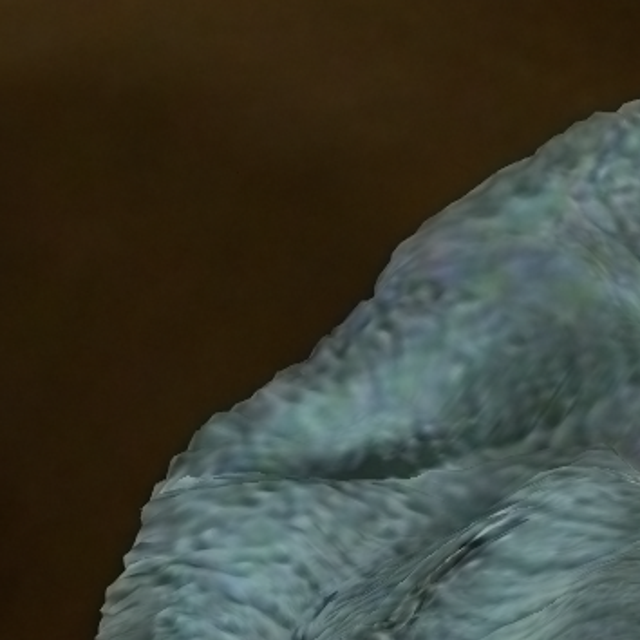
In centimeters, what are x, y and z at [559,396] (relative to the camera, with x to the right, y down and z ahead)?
(2.9, 0.9, 34.5)

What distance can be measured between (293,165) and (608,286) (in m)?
0.358

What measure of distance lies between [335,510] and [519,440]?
0.028 m

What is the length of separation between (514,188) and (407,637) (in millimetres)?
98

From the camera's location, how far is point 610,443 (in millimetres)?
339

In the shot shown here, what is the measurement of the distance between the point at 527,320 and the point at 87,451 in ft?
1.018

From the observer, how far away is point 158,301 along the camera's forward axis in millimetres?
682

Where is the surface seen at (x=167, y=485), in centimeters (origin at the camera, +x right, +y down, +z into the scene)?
(-1.8, 2.0, 34.0)

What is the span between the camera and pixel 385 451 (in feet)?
1.131

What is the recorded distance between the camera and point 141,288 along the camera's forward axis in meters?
0.684

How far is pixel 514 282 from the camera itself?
36.0 cm

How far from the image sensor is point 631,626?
0.923ft

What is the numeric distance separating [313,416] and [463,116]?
0.388m

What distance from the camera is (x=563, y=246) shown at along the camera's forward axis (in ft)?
1.203

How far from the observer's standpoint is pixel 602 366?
0.344 m

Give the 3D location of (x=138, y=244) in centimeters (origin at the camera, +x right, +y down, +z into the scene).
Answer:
(-4.4, -1.8, 69.4)

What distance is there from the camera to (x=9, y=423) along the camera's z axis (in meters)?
0.657

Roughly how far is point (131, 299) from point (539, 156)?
303 millimetres
